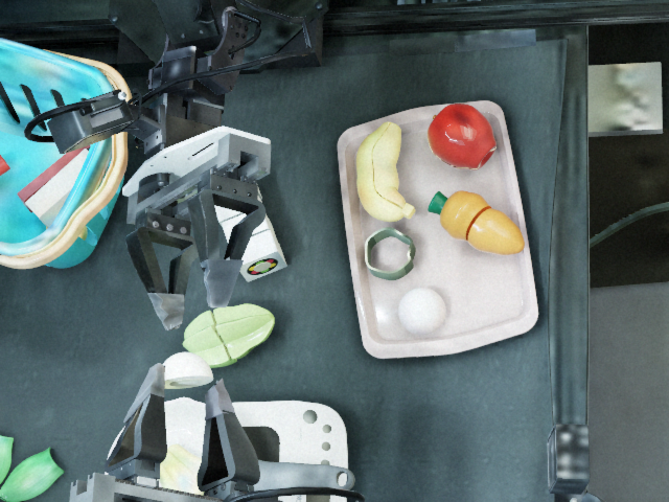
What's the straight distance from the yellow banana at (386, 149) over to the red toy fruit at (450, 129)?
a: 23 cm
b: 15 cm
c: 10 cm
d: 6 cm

d

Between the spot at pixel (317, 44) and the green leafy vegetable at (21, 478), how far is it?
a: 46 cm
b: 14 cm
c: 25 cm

a

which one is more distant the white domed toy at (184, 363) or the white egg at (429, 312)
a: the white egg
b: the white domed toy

a

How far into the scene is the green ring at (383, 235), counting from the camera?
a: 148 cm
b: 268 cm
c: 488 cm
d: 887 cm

a

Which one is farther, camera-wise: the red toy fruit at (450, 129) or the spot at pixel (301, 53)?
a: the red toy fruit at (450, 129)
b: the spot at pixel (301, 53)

a

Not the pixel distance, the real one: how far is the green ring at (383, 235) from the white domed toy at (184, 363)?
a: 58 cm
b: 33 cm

b

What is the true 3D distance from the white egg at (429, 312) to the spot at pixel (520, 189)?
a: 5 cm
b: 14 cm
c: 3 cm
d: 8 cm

b

